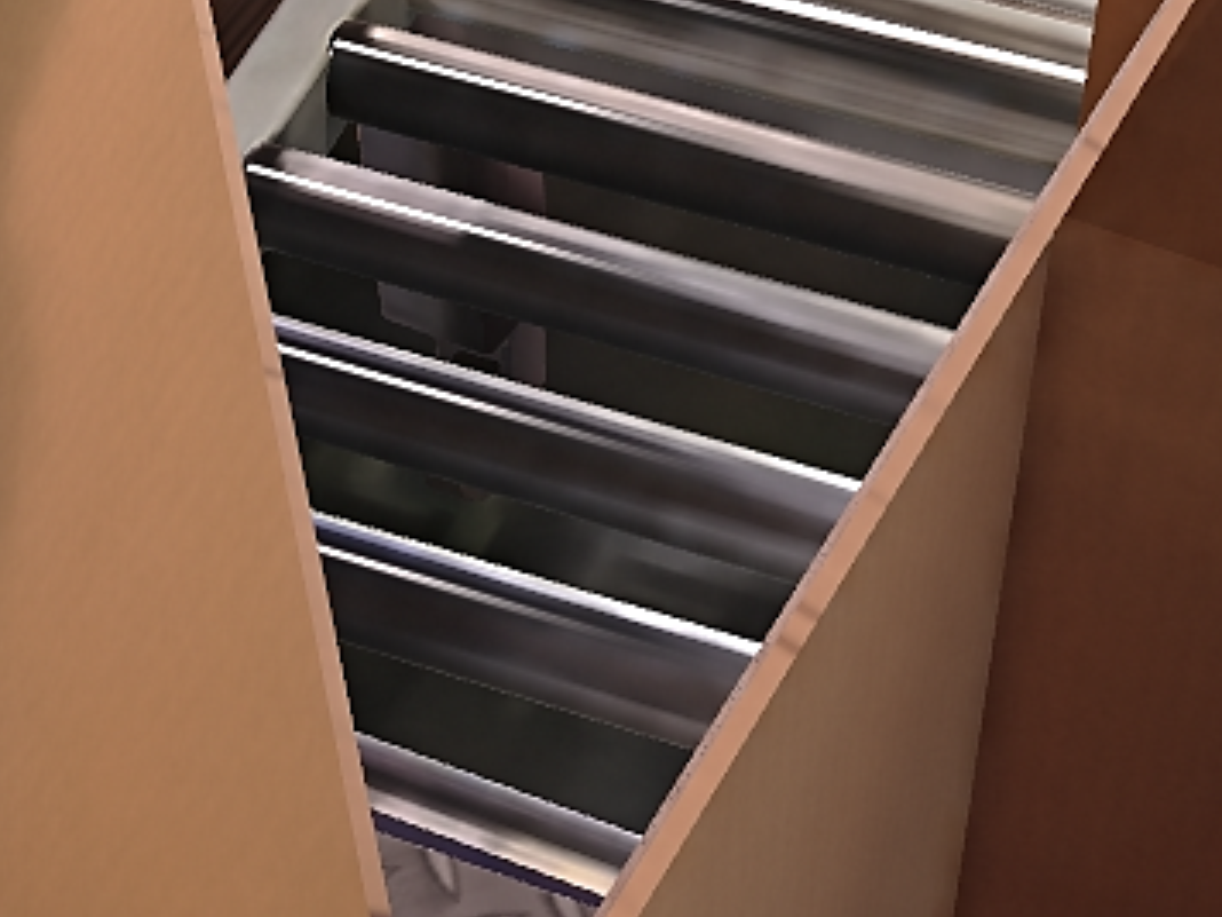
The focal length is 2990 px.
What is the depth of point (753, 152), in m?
1.109
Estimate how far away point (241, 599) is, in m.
0.426
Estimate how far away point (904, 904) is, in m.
0.737
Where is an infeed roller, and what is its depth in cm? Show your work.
Position in the image: (547, 262)
Opposite edges: (572, 335), (601, 234)
Apparent size = sqrt((601 - 572)**2 + (335 - 234)**2) = 105 px
Real size ~ 3.8 cm
Distance from the camera = focal length * real size / apparent size = 2990 * 3.8 / 105 = 108.2 cm
